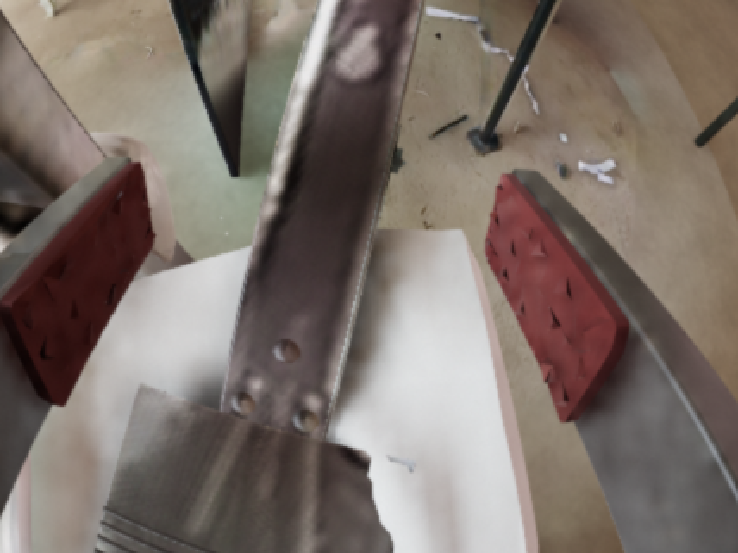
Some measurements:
How much distance separates the camera from the metal spring clamp at (243, 519), in m? 0.082 m.
How much distance separates the camera from the spot at pixel (214, 314), in m? 0.101 m.
How much distance separates the camera from the spot at pixel (347, 369), in m? 0.097 m.
